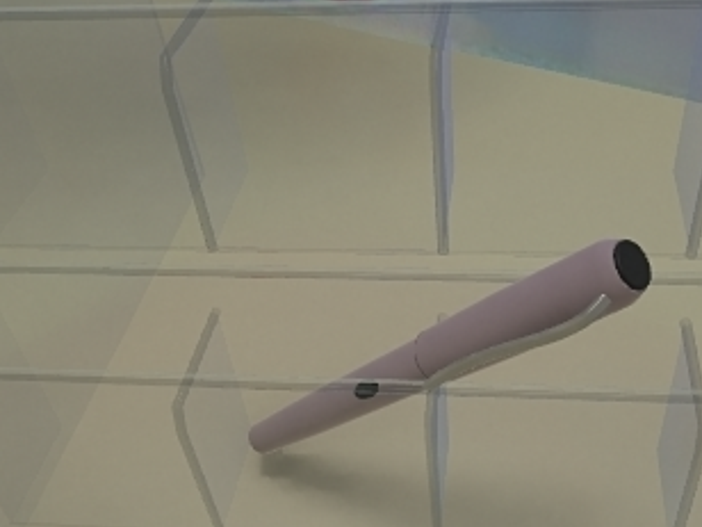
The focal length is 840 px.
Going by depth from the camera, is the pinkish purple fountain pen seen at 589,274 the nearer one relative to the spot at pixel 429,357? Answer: yes
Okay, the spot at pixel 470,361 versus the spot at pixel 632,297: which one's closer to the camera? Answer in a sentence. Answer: Depth-wise, of the spot at pixel 470,361 and the spot at pixel 632,297, the nearer is the spot at pixel 632,297.
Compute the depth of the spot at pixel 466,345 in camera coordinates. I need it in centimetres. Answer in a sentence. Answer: The range from the camera to the spot at pixel 466,345 is 17.2 centimeters.
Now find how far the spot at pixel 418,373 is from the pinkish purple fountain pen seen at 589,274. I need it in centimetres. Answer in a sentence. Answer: The distance of the pinkish purple fountain pen seen at 589,274 from the spot at pixel 418,373 is about 5.2 centimeters.
